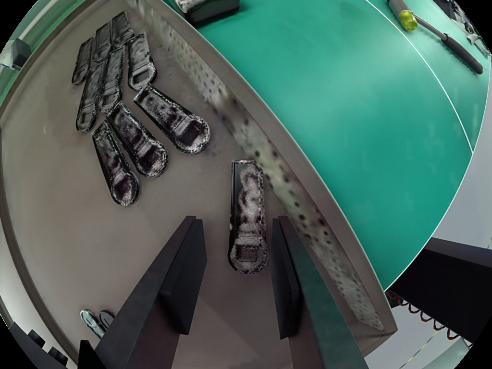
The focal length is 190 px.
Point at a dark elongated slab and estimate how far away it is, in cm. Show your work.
Pixel: (252, 234)
Endpoints: (247, 160), (247, 274)
Size in pixels = 274 - 160 = 114 px
Actual size: about 5.7 cm
Distance from the camera = focal length * actual size / size in pixels = 190 * 5.7 / 114 = 9.5 cm
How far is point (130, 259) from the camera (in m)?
0.09
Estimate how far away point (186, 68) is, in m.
0.09
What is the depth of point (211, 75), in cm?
7.9
